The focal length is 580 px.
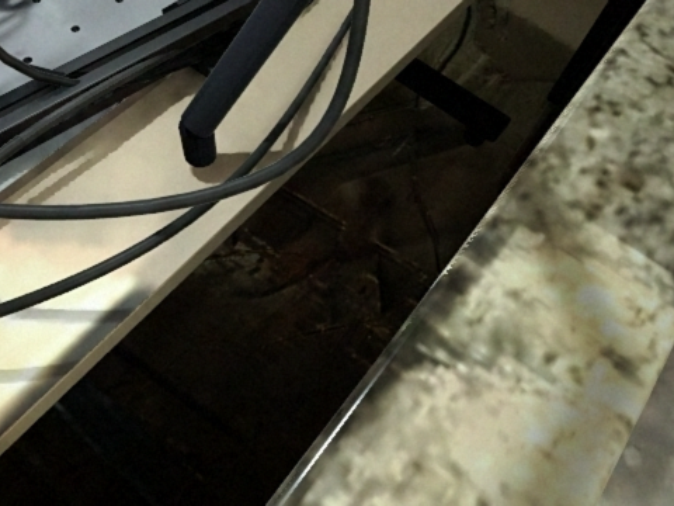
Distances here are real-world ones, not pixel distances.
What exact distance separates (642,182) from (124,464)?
858mm

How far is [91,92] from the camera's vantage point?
0.339 metres

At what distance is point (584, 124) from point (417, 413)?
0.574 ft

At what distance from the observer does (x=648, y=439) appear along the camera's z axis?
1.258 ft

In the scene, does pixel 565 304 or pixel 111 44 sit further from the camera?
pixel 111 44

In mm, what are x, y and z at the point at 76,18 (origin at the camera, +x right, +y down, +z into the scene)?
(-182, -163, 397)

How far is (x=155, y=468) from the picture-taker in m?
0.898

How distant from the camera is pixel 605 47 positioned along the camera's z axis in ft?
3.204

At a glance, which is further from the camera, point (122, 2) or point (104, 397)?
point (104, 397)

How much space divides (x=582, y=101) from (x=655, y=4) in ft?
0.325

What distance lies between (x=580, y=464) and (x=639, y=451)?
19.5 cm

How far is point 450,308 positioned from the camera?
0.242 metres

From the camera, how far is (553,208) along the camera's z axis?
27.2 centimetres

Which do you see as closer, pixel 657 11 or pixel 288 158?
pixel 288 158

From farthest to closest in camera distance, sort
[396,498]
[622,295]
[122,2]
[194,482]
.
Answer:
[194,482] → [122,2] → [622,295] → [396,498]

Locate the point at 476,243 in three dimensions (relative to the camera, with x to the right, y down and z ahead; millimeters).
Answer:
(61, -4, 258)

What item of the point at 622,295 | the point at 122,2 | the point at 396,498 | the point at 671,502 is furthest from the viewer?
the point at 122,2

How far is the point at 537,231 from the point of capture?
26.5 cm

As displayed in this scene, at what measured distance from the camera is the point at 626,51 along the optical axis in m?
0.326

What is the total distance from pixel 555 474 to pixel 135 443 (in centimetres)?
83.2

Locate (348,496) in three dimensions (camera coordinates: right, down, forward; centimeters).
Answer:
(0.4, 8.6, 20.4)

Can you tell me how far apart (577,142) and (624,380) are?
0.119 metres

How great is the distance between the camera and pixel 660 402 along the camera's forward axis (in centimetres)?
39.6
